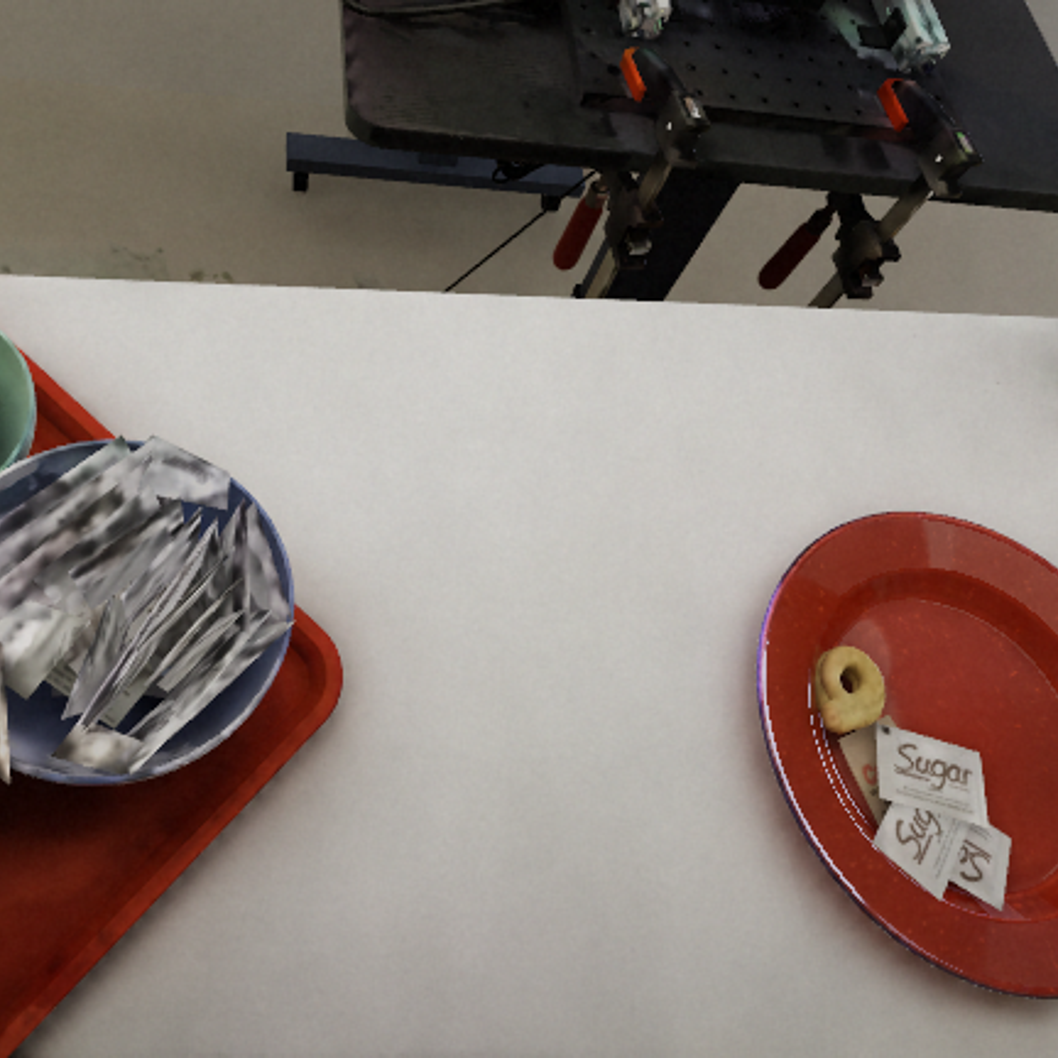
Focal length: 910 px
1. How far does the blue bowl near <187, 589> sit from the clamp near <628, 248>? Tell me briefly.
Somewhere around 17 inches.
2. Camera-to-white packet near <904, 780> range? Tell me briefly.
Around 19 inches.
